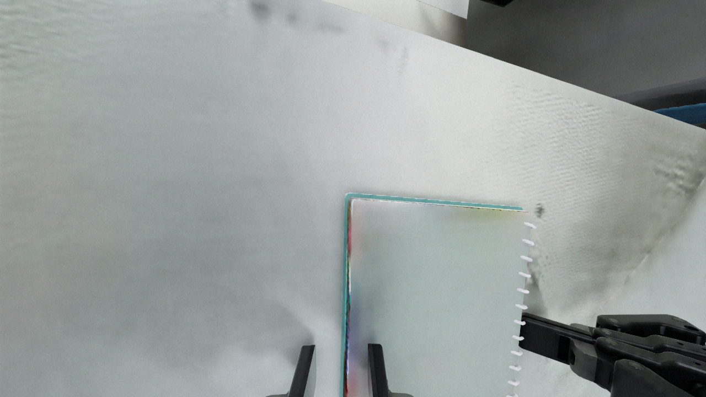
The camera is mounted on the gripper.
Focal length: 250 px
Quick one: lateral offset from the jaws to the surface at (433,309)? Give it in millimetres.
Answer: It's 52 millimetres right.
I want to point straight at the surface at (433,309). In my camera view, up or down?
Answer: Nudge it up.
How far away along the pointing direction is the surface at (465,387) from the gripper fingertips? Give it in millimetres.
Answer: Approx. 27 millimetres.
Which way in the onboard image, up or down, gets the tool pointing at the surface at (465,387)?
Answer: Camera frame says down.
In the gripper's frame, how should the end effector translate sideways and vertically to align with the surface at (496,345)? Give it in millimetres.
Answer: It's 101 millimetres right and 16 millimetres down in the gripper's frame.
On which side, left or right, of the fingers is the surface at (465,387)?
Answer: Going by the photo, right.
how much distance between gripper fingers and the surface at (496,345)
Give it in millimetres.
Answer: The gap is 107 millimetres.
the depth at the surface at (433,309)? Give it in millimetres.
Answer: Depth: 144 millimetres.
